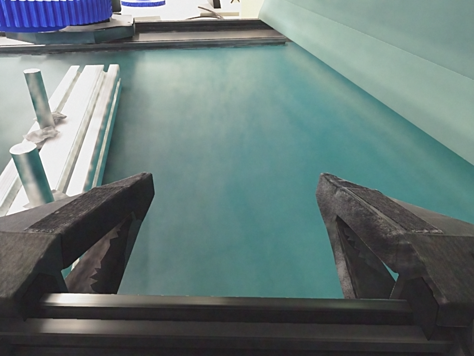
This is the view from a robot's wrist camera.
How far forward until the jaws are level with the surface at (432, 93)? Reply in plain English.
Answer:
About 7.8 inches, forward only.
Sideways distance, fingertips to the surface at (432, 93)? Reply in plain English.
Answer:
Should be 7.2 inches to the right.
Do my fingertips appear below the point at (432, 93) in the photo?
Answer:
Yes.
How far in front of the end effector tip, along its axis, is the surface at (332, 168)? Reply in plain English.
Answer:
Something like 5.6 inches.
